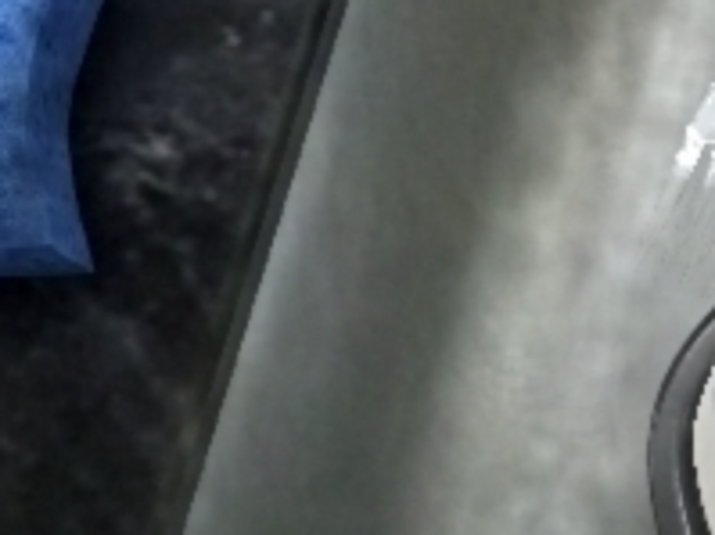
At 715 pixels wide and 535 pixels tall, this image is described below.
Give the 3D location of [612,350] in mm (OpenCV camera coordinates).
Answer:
(59, 19, 628)

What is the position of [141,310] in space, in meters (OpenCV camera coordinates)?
(-0.039, 0.008, 0.504)

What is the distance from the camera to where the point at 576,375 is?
0.627 m

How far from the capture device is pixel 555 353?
0.627 metres

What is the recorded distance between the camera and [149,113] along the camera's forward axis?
1.687 feet

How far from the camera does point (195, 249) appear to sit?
0.504 metres

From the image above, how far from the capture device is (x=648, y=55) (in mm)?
642

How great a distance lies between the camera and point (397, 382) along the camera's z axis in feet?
1.955

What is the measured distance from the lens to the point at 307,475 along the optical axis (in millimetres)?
557

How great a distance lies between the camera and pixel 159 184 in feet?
1.672

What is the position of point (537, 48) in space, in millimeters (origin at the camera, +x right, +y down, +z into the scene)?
(41, -51, 629)

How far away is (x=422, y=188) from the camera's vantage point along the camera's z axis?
0.585m
